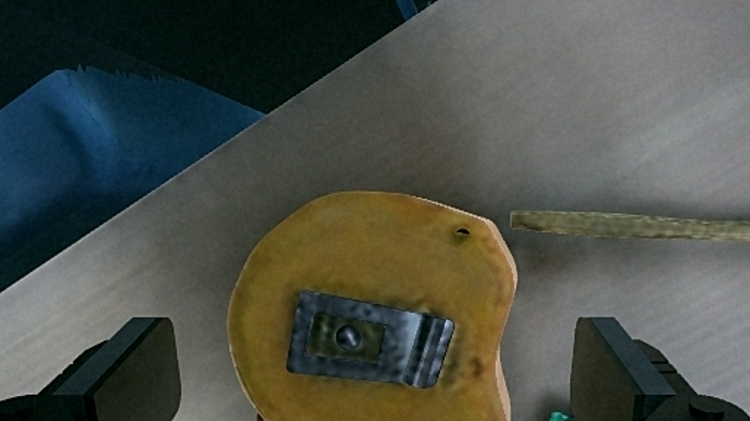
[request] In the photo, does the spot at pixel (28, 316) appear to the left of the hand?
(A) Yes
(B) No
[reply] A
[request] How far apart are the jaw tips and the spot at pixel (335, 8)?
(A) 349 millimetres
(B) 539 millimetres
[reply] A
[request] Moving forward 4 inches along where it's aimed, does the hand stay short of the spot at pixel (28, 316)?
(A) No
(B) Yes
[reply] A
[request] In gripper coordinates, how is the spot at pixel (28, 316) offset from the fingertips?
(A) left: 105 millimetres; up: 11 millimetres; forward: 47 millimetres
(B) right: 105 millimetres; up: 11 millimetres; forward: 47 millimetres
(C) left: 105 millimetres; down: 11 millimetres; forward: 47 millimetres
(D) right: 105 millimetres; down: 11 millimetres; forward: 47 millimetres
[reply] C
